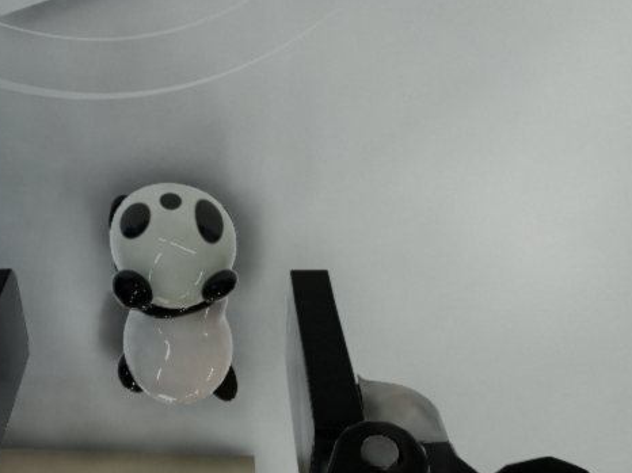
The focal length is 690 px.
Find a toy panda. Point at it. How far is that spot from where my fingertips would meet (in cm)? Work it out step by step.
Where the fingertips would meet: at (155, 298), depth ≈ 13.3 cm
Toy panda: at (152, 233), depth ≈ 11.8 cm
Ahead = object depth - fingertip depth = 11.8 - 13.3 = -1.5 cm
Right of the fingertips ≈ 0.1 cm
Down from the fingertips ≈ -1.2 cm
Total distance = sqrt(ahead^2 + right^2 + down^2) = sqrt((-1.5)^2 + 0.1^2 + (-1.2)^2) = 1.9 cm
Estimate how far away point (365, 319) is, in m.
0.152
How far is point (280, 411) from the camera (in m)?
0.168
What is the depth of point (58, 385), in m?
0.163
